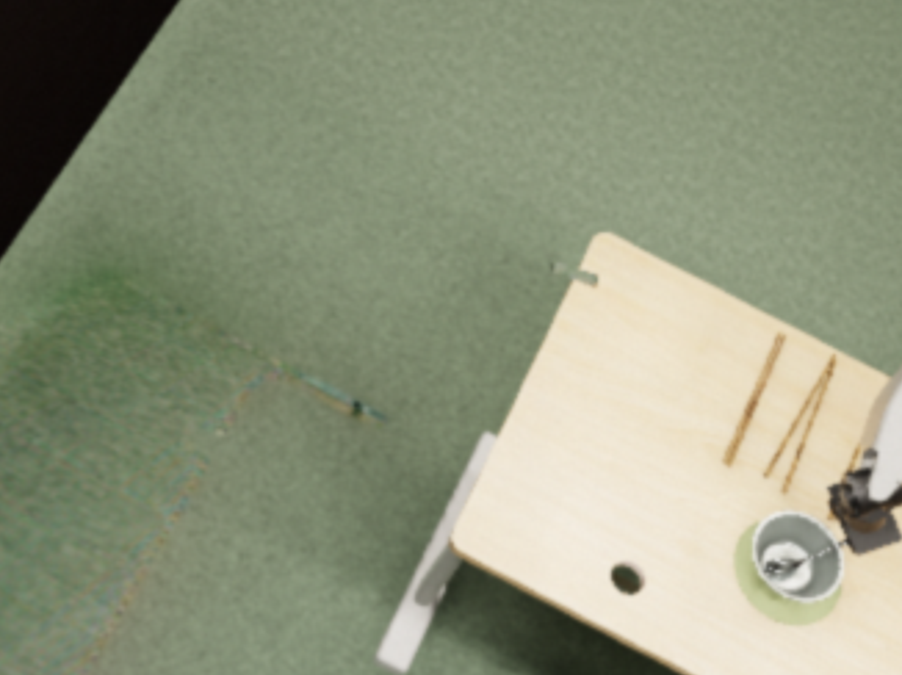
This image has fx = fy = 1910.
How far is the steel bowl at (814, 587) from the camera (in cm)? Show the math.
Physical size ≈ 13.8 cm
Edge pixels: (762, 520), (833, 591)
Size in pixels = √((833 − 762)² + (591 − 520)²) = 100 px
Distance = focal length × physical size ÷ size in pixels = 1910 × 13.8 ÷ 100 = 263.6 cm
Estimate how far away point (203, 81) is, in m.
3.718
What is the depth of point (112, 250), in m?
3.516
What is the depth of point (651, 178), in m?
3.812
